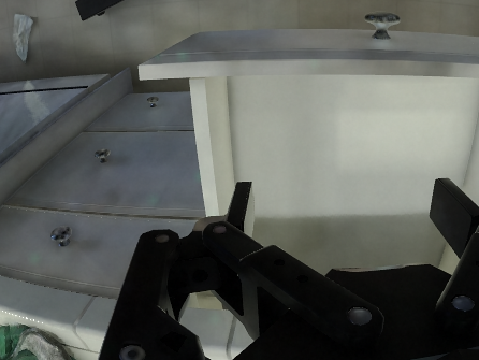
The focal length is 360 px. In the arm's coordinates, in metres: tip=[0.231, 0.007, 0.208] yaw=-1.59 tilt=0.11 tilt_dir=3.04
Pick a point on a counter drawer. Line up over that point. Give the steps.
Counter drawer: at (151, 182)
Going straight down, the gripper lands at: (311, 79)
Offset right in the picture ≈ -0.240 m
Offset up in the picture ≈ -0.197 m
Picture right, in the arm's axes = (cos(yaw), sin(yaw)) = (cos(-1.59), sin(-1.59)) = (-0.019, -1.000)
Picture up, in the arm's axes = (-sin(yaw), cos(yaw)) = (1.000, -0.019)
Move = offset right × picture right + offset up × picture up = -0.240 × (-0.019, -1.000) + (-0.197) × (1.000, -0.019) = (-0.192, 0.244) m
New position = tip + move = (0.231, 0.007) + (-0.192, 0.244) = (0.039, 0.251) m
Length of the move = √((-0.192)² + 0.244²) = 0.310 m
Lined up already (within 0.02 m)? 0.310 ≥ 0.02, so no
